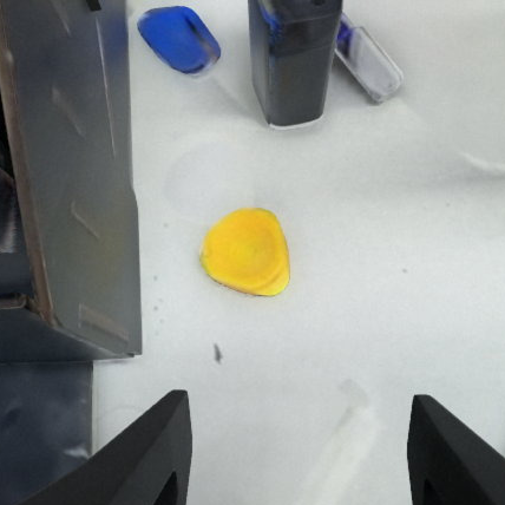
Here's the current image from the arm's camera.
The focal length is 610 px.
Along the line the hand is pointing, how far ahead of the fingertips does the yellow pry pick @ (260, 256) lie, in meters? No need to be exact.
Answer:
0.09 m.
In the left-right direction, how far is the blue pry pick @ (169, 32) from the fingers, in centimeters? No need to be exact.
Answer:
Looks like 5 cm to the left.
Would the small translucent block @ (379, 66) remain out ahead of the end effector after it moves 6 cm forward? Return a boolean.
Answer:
True
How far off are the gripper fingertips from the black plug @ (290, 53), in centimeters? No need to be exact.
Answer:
About 11 cm from the black plug @ (290, 53).
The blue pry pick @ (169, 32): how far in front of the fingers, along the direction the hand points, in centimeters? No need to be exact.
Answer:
15 cm more.
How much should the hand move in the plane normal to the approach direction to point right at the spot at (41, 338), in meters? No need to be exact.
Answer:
It's 0.06 m to the left and 0.01 m down.
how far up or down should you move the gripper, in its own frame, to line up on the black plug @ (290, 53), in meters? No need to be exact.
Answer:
Go 0.05 m up.
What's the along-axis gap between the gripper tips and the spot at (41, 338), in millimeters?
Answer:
38 mm ahead.
